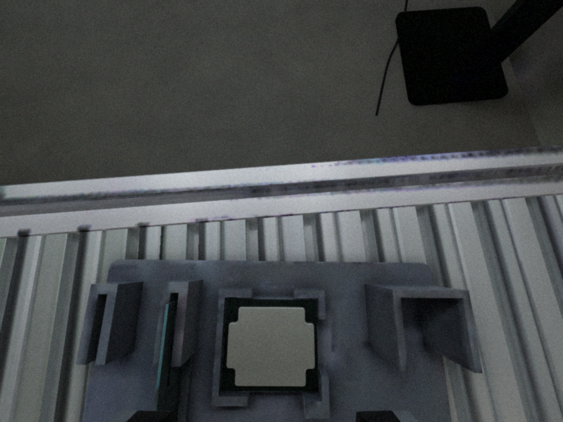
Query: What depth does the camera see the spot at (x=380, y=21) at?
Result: Roughly 126.6 cm
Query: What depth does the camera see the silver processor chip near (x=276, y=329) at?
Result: Roughly 13.3 cm
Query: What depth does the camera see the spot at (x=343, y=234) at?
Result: Roughly 16.6 cm
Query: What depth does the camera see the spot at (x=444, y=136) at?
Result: Roughly 110.6 cm
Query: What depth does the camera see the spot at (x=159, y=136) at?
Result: Roughly 109.0 cm
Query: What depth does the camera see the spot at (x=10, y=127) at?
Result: Roughly 109.3 cm
